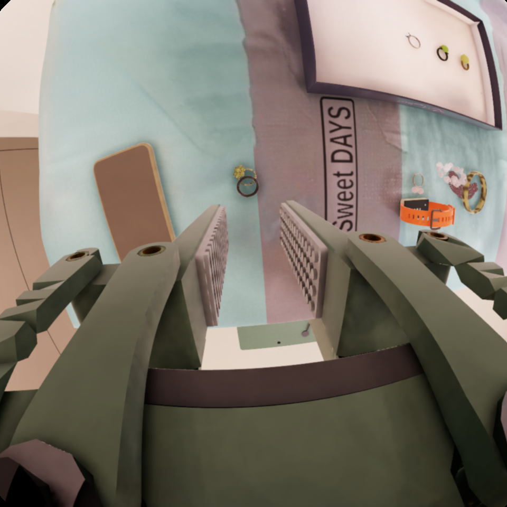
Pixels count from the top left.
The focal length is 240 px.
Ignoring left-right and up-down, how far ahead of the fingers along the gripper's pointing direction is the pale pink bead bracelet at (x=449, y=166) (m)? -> 0.128 metres.
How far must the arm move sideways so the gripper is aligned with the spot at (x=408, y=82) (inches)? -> 7.5 inches right.
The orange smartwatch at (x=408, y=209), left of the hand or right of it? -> Right.
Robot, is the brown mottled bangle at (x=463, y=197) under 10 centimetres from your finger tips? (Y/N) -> N.
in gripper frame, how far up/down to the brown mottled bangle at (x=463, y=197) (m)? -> 0.013 metres up.
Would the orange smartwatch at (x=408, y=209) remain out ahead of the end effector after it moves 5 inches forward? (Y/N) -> N.
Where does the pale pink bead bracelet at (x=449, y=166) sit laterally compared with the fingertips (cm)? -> 26.0 centimetres right.
